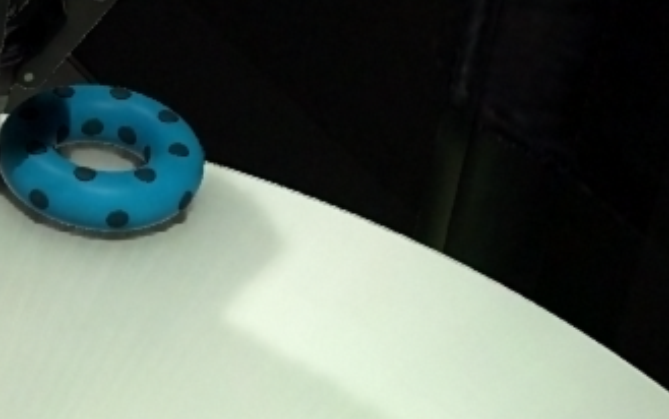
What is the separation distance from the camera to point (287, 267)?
1.077 meters

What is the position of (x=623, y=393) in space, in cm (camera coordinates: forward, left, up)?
(104.7, -12.8, -8.2)

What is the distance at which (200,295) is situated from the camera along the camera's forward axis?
1048mm

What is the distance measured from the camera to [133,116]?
111.0cm

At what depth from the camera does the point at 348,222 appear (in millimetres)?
1115

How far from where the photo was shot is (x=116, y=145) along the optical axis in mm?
1122

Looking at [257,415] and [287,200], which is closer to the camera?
[257,415]

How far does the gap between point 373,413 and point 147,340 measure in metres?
0.103

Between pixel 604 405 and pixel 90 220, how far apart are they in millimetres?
244

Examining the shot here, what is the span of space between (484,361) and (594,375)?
0.050 meters

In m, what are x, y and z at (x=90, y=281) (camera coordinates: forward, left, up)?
(1.042, 0.108, -0.032)

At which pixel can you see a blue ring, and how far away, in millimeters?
(102, 210), 1055 millimeters

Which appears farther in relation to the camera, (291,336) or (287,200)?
(287,200)

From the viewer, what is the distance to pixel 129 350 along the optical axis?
100.8 cm

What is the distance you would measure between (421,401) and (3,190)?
22.3 centimetres

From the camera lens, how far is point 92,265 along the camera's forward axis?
1.052 meters

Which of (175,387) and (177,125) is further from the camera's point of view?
(177,125)

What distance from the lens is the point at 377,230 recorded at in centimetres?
111.4
